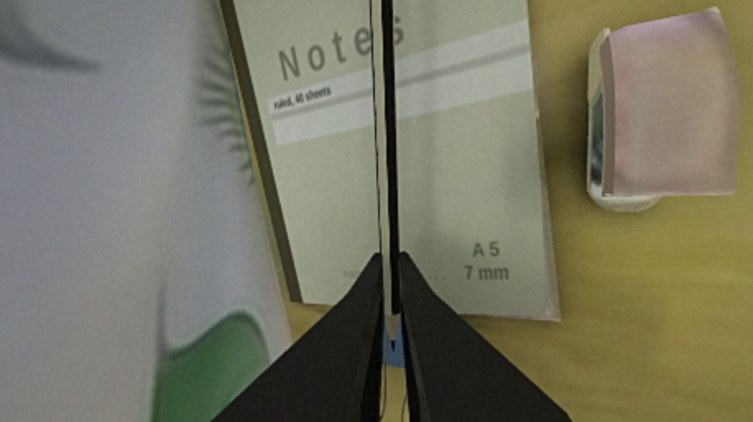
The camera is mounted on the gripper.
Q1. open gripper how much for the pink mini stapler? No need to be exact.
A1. 0.04 meters

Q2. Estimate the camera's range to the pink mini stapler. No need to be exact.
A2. 0.07 meters

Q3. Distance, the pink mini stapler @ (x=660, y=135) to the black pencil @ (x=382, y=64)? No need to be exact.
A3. 0.08 meters

